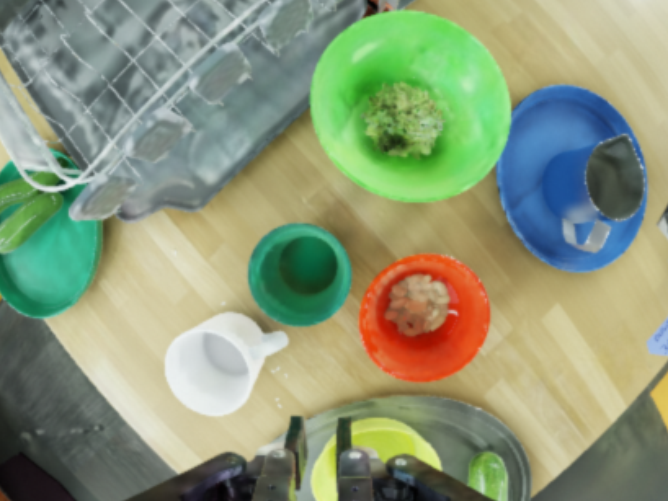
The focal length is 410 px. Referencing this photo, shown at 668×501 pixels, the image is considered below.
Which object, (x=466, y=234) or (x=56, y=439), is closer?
(x=466, y=234)

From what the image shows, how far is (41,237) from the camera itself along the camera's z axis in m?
0.38

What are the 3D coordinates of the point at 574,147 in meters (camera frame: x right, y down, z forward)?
(0.243, -0.104, 0.358)

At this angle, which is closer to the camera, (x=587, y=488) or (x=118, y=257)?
(x=118, y=257)

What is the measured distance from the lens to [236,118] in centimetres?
34.5

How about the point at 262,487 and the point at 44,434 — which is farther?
the point at 44,434

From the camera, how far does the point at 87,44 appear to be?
33.6 cm

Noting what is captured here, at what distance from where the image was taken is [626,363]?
373 millimetres

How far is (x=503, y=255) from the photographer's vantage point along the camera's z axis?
369 millimetres

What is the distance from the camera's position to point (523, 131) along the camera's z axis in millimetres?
359

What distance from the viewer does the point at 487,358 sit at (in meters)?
0.38

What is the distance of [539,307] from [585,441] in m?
0.19

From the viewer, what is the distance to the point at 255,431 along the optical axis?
38.4 cm

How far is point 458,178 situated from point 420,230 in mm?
69

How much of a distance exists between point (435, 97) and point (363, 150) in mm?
88

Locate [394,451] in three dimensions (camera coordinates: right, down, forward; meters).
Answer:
(0.061, 0.202, 0.375)

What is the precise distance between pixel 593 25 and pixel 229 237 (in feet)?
1.52
